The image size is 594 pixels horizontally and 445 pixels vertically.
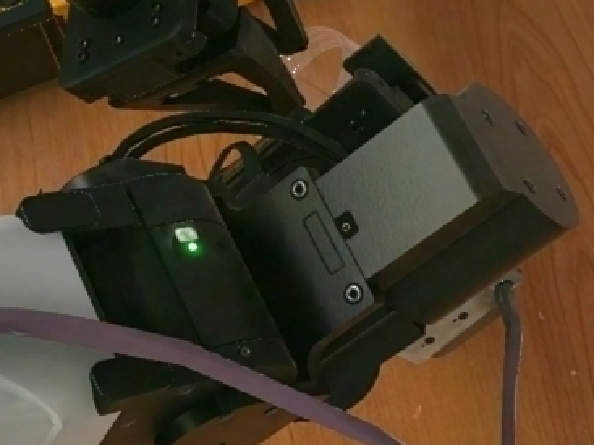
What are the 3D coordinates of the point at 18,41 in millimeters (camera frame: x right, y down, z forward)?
(-147, -96, 654)

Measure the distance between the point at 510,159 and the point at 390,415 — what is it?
0.931 ft

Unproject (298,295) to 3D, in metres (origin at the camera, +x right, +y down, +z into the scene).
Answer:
(0.001, 0.022, 0.364)

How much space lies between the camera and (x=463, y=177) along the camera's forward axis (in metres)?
0.338

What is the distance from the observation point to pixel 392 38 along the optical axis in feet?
2.302

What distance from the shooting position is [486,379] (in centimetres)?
61.9

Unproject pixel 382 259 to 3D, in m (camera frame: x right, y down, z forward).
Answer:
(0.025, 0.011, 0.349)

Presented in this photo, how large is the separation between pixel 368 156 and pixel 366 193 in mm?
11

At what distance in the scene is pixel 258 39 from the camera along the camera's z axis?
46.9 cm

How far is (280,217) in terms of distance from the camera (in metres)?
0.370

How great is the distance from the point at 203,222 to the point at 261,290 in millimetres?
37

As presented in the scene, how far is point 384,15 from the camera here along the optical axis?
27.87 inches

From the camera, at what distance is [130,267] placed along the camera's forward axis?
1.081ft

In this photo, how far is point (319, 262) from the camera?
1.184 ft

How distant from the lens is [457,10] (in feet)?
2.317
